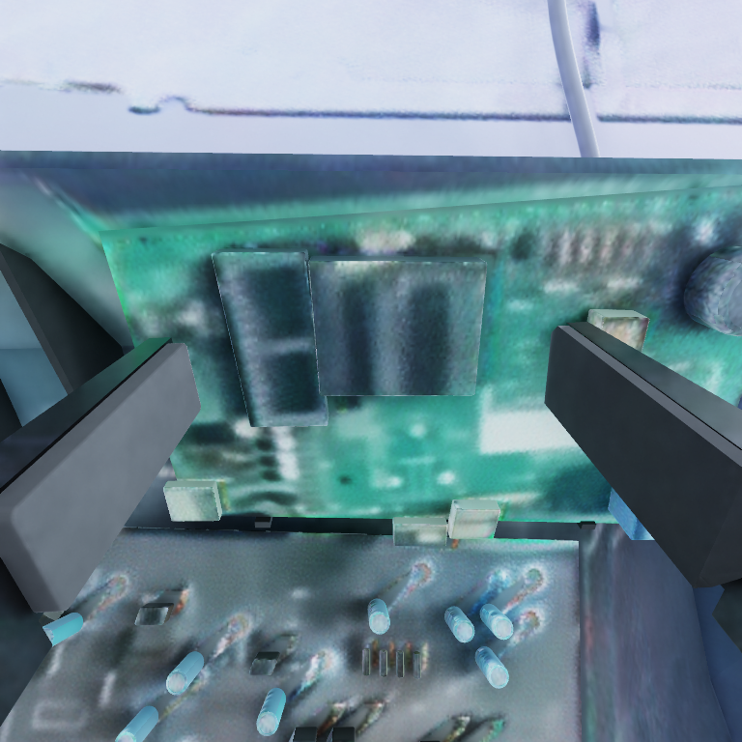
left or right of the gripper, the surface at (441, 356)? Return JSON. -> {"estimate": "right"}
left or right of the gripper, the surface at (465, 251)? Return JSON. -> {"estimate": "right"}
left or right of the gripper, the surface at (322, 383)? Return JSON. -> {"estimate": "left"}
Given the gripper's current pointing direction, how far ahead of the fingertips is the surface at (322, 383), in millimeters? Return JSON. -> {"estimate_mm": 8}
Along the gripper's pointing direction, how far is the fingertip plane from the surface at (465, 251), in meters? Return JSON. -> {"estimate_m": 0.014}
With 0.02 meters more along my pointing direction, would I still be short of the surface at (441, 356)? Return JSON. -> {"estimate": false}
